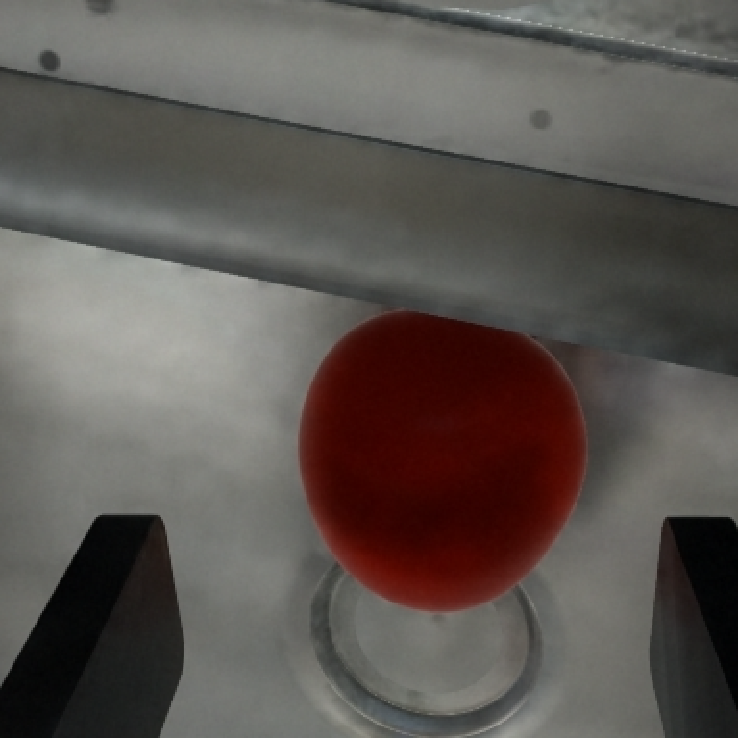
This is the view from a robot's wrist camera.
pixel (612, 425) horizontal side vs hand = right
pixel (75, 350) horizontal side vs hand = left
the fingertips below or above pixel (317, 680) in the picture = above
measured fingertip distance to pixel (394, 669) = 3.1 inches
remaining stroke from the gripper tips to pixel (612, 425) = 1.8 inches
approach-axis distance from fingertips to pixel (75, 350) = 2.4 inches
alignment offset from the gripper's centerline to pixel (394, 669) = 0.3 inches to the left; 2.4 inches down
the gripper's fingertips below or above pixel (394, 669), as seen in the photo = above
